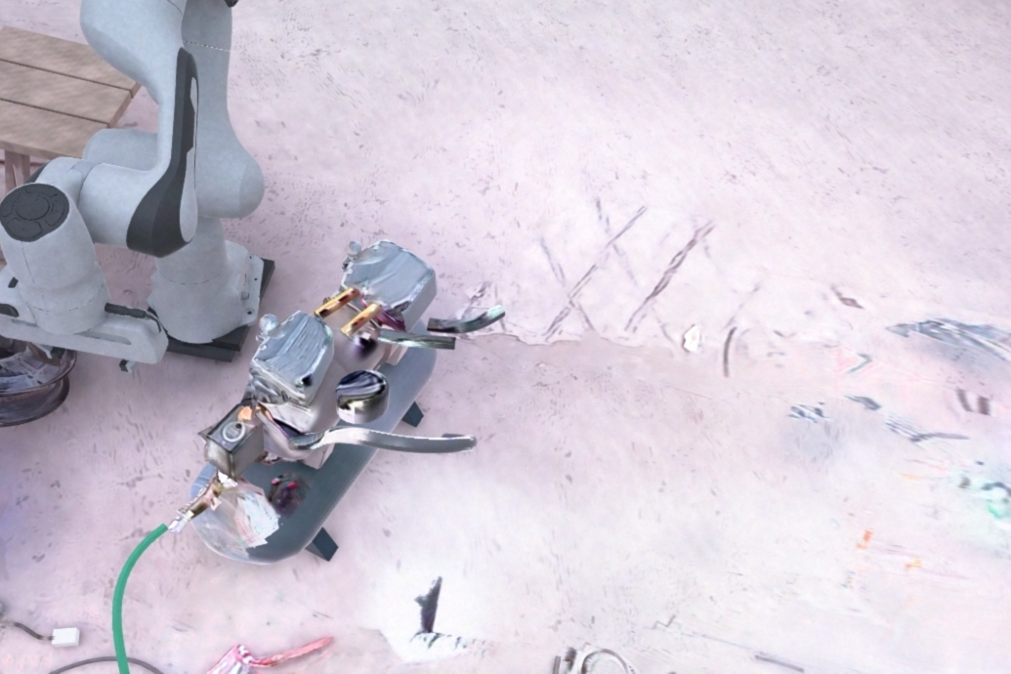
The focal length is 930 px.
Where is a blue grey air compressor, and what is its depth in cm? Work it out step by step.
Position in the image: (282, 474)
Opposite edges: (268, 564), (431, 267)
Size in pixels = √((431 − 268)² + (564 − 267)²) = 339 px
True size ≈ 49.8 cm
Distance = focal length × true size ÷ size in pixels = 930 × 49.8 ÷ 339 = 136.6 cm
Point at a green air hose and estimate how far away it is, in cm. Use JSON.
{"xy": [119, 634], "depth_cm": 115.7}
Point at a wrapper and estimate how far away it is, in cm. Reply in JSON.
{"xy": [231, 659], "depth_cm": 139.3}
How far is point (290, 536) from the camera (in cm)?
135.1
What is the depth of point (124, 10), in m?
1.101
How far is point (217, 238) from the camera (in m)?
1.487
